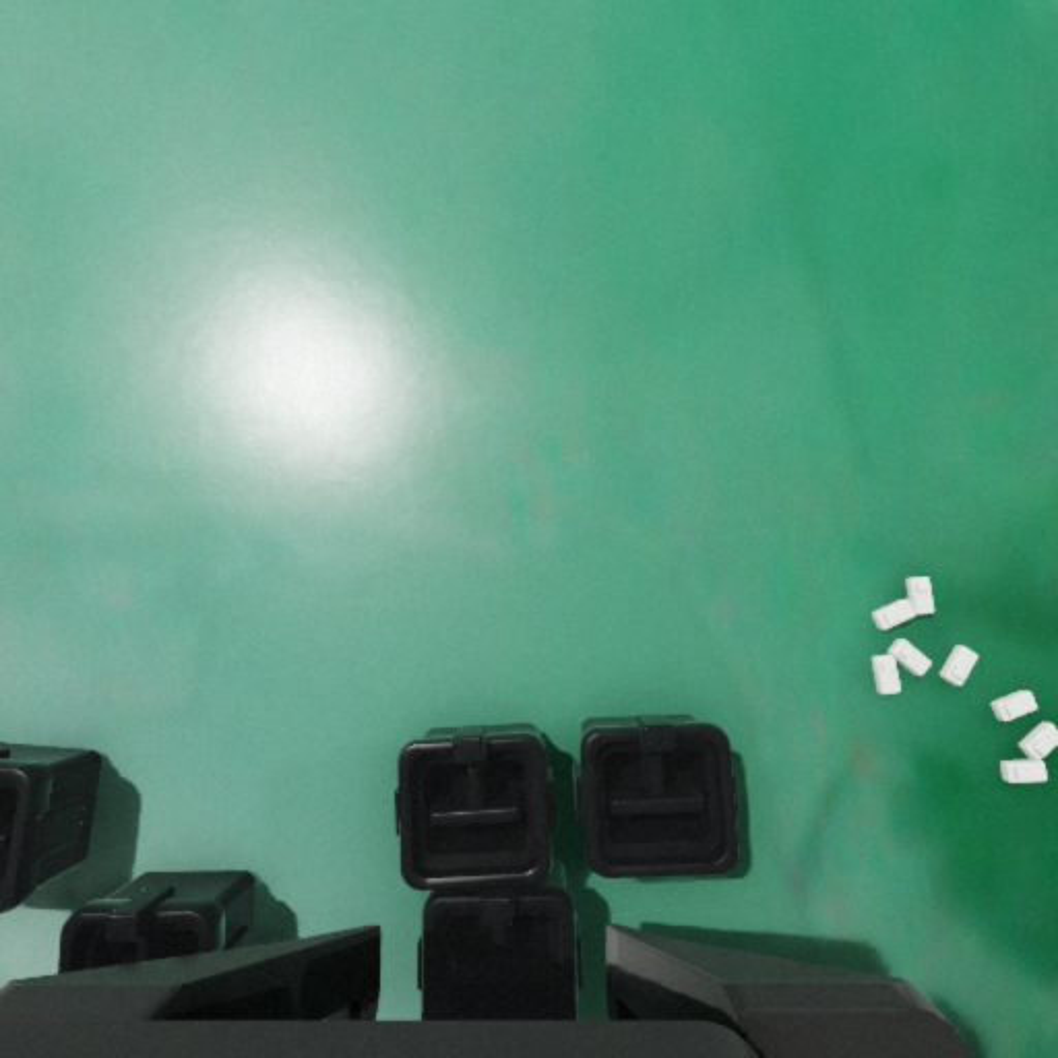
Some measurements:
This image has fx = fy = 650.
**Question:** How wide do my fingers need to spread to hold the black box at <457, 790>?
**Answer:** About 1.3 inches.

